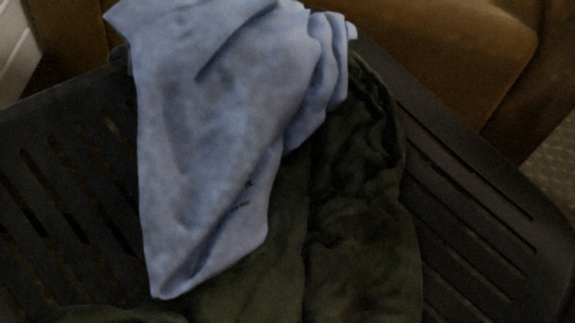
**Is the light blue cloth at pixel (201, 187) more distant from the camera than 27 centimeters? Return JSON.**
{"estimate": true}

**the black office chair at pixel (556, 285) further than 20 centimeters from cam
Return JSON.**
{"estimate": true}

**Answer this for the image: the surface at (304, 235) closer to the camera than the surface at (507, 125)? Return JSON.**
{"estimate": true}

